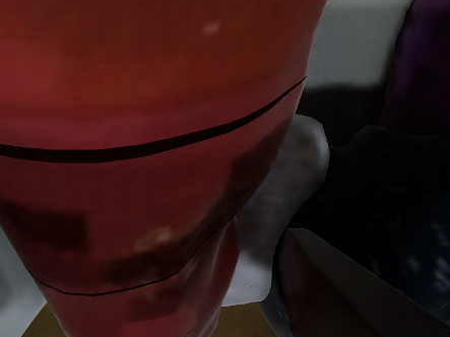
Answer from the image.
Input: Align with the point at (413, 4): left or right?
Output: Right
Input: Is the pointing axis of your fingers within 30 mm of the point at (397, 286)? Yes or no?
Output: No
Input: Tell me whether the jaws would still fall short of the point at (413, 4) once pushed 200 mm along their axis. Yes or no?
Output: No
